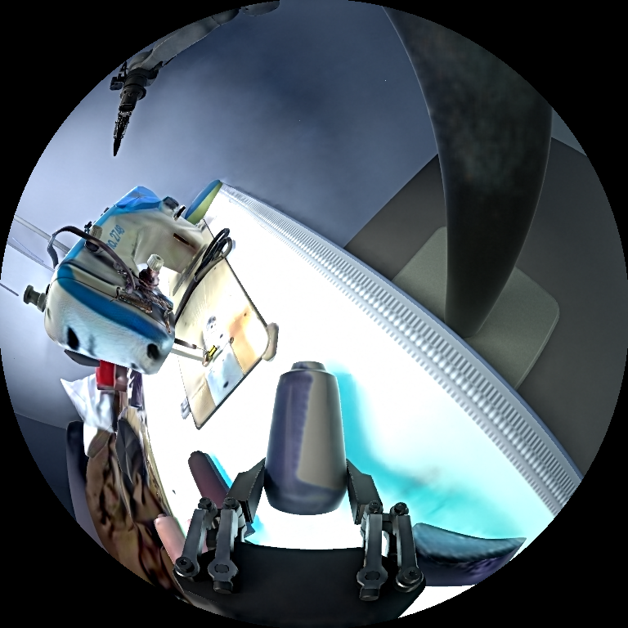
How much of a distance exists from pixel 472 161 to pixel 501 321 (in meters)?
0.584

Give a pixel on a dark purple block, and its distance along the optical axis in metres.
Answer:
(421, 531), 0.082 metres

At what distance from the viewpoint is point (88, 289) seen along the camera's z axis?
0.117m

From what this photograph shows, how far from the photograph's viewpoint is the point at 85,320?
116 millimetres

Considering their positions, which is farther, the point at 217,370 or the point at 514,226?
the point at 217,370

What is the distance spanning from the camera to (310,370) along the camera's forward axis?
0.147 m

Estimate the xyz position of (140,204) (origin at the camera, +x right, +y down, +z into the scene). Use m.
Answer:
(-0.319, -0.200, 0.273)

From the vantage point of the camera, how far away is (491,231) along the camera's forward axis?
174mm

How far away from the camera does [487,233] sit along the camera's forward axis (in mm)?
180

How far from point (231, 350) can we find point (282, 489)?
0.190 meters

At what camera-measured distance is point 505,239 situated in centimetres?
17.2

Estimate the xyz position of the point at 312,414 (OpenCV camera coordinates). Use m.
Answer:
(-0.001, 0.063, 0.128)

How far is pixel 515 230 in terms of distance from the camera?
6.06 inches

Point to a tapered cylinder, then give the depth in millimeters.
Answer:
[310,476], 105 millimeters

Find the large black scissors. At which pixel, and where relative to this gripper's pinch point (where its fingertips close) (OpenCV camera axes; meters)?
(199, 271), offset (-0.210, -0.193, 0.227)

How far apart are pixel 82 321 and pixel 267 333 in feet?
0.650

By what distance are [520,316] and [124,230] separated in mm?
944

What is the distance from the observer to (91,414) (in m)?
0.400

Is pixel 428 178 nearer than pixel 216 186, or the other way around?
pixel 216 186

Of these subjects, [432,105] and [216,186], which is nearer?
[432,105]
